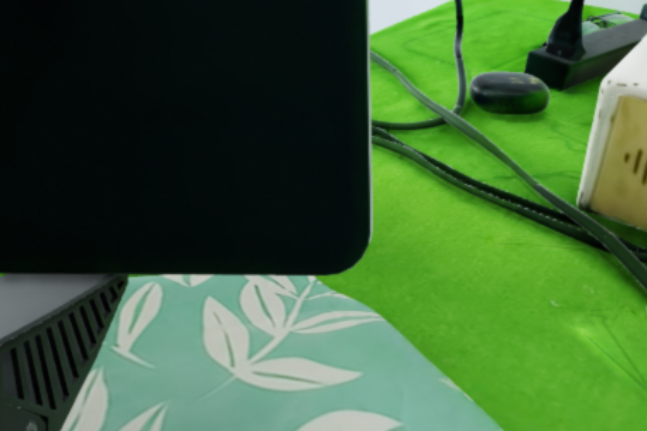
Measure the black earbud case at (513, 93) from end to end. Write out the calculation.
Real size ~ 5.6 cm
Edge pixels: (469, 93), (549, 93)
Apparent size = 549 - 469 = 80 px
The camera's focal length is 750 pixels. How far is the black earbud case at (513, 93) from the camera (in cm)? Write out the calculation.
Depth = focal length * real size / apparent size = 750 * 5.6 / 80 = 52.5 cm
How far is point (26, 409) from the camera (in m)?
0.141
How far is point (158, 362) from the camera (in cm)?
28.5
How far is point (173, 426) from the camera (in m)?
0.258
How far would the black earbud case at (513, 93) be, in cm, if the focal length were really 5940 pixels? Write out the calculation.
Depth = focal length * real size / apparent size = 5940 * 5.6 / 80 = 415.8 cm
